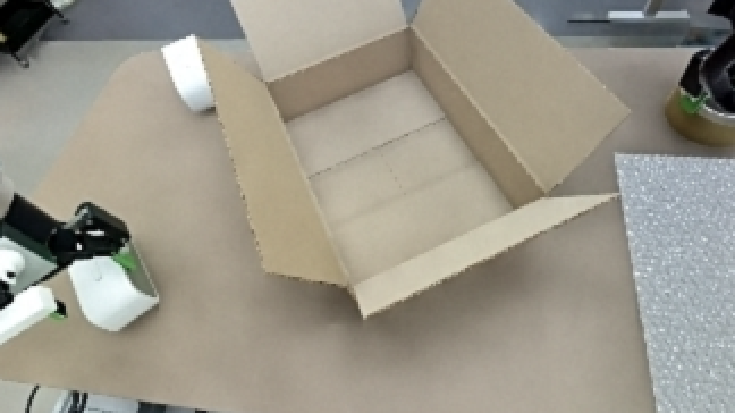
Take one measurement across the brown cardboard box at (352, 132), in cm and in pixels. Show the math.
Actual span: about 36.7 cm
Endpoints: (238, 187), (552, 38)
Span in pixels = sqrt((552 - 238)^2 + (187 - 38)^2) = 348 px
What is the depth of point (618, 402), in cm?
45.1
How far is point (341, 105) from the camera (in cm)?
70.7
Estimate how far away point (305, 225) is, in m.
0.44
